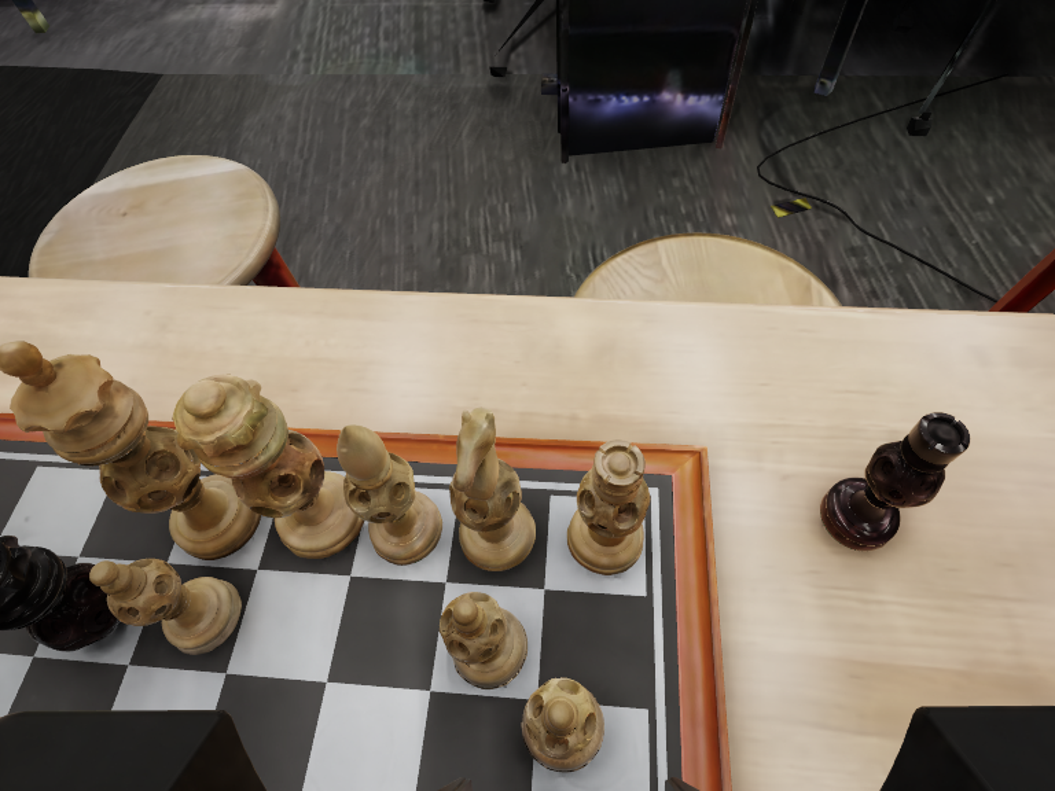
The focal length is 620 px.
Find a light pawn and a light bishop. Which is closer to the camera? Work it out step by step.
Light pawn: pixel (577, 732), depth ≈ 17.3 cm
Light bishop: pixel (399, 507), depth ≈ 21.4 cm
Compare the depths: 17.3 < 21.4
Closer: light pawn
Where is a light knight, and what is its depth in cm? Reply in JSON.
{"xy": [478, 470], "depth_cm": 19.7}
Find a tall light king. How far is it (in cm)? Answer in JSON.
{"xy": [135, 481], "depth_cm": 20.8}
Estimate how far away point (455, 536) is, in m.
0.258
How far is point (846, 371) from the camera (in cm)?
31.2
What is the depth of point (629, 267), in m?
0.769
